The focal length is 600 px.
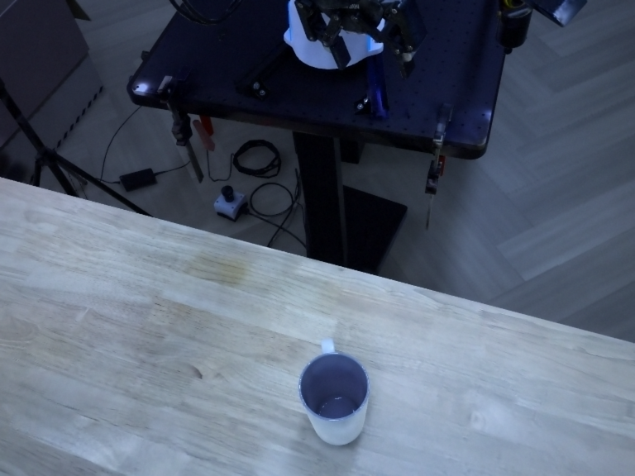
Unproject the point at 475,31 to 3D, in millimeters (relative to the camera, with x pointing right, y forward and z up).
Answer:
(298, 1138, 391)

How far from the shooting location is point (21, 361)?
89.9 cm

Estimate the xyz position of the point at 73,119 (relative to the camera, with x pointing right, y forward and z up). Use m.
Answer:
(-0.884, 2.173, 0.429)

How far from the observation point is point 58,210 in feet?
3.49

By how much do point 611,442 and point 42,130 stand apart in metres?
1.93

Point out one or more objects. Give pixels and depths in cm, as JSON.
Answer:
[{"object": "power brick", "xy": [138, 178], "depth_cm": 198.9}, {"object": "white mug", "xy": [341, 393], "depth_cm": 81.7}, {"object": "stop button", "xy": [232, 199], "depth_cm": 186.4}]

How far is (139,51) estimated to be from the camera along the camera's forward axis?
2.42 metres

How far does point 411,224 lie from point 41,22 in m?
1.33

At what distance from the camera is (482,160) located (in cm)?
196.4

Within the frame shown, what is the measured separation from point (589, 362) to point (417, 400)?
24.6 centimetres

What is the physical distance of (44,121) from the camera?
2.04 m

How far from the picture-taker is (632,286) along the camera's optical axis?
5.463ft

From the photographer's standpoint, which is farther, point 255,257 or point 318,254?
point 318,254

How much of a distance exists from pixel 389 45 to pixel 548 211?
1.33 meters

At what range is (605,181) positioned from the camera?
74.01 inches

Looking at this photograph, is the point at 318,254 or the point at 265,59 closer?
the point at 265,59

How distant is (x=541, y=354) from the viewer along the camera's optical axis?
0.85m

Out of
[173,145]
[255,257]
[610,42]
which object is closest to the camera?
[255,257]
